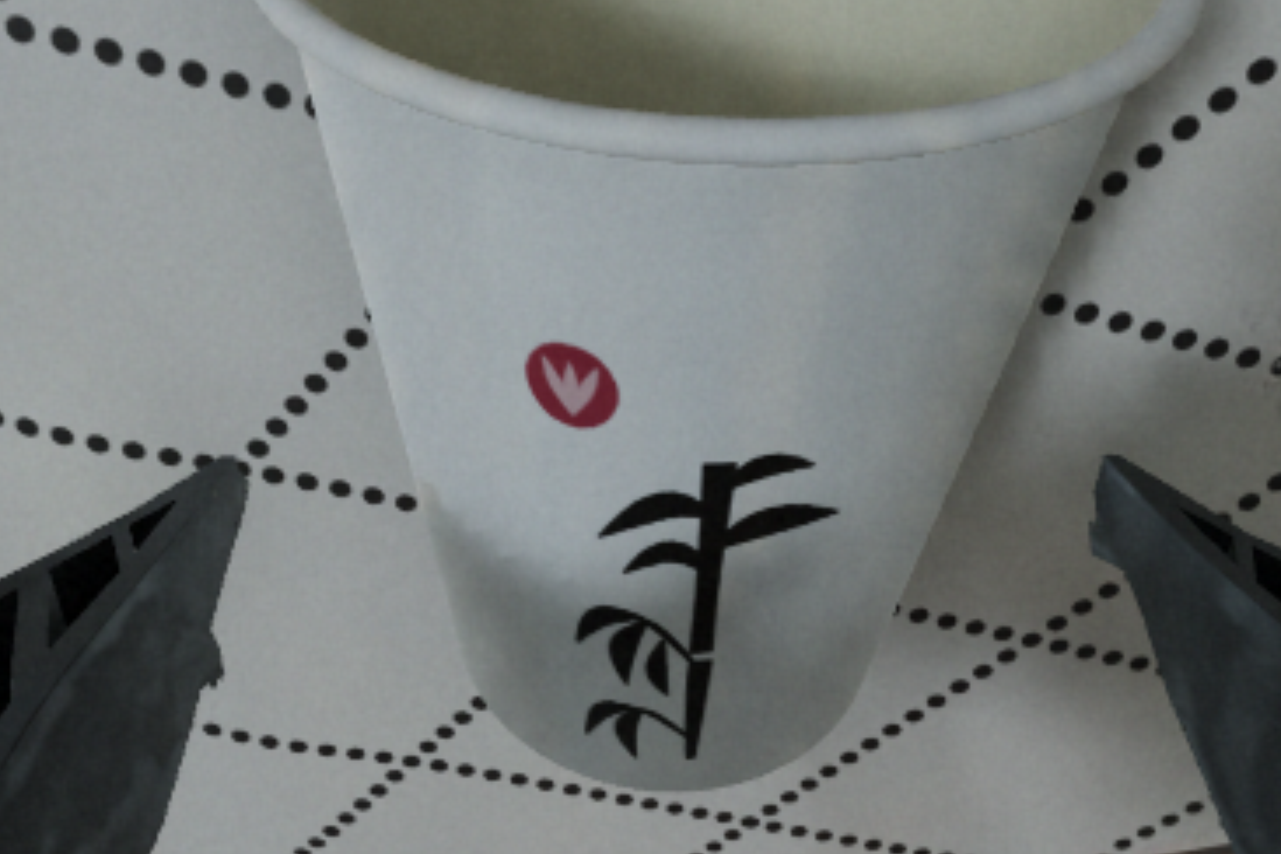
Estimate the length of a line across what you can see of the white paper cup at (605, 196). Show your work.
True size ≈ 6.0 cm
Edges: (283, 33), (990, 392)
Size in the image = √((990 - 283)² + (392 - 33)²) = 793 px
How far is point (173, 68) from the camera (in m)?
0.14
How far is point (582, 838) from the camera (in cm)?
22.7
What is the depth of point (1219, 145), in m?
0.15
